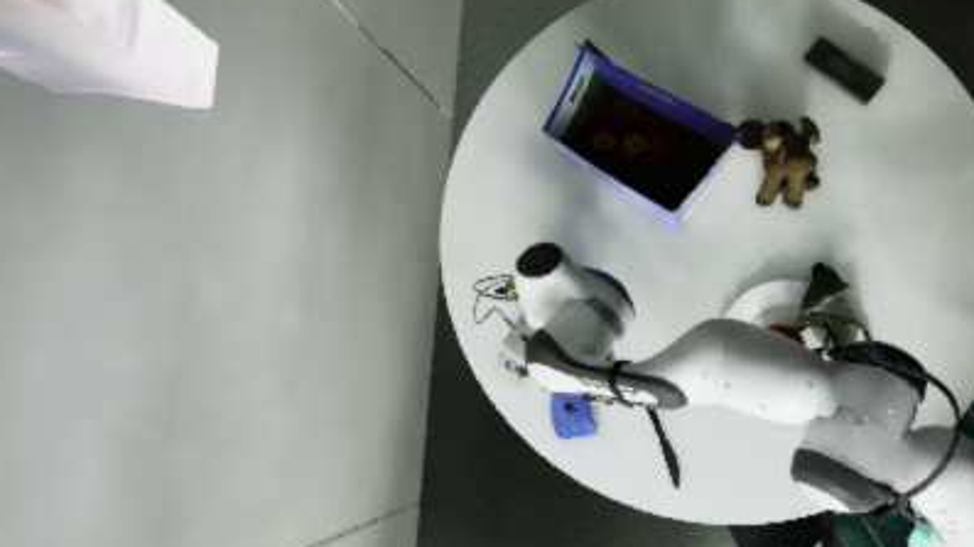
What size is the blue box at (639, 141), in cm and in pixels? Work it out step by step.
Actual size ≈ 26.0 cm
Opposite edges: (560, 95), (711, 182)
Size in pixels = √((711 - 560)² + (182 - 95)²) = 174 px
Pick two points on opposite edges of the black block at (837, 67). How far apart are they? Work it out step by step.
Actual size ≈ 12.4 cm
Opposite edges: (809, 48), (875, 93)
Size in pixels = √((875 - 809)² + (93 - 48)²) = 80 px
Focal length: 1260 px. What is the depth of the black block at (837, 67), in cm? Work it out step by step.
Distance from the camera = focal length · actual size / size in pixels = 1260 · 12.4 / 80 = 195.3 cm
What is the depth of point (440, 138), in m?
3.18
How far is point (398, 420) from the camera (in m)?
2.90
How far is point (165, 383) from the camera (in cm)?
164.9
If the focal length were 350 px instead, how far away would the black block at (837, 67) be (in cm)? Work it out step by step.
Distance from the camera = focal length · actual size / size in pixels = 350 · 12.4 / 80 = 54.2 cm
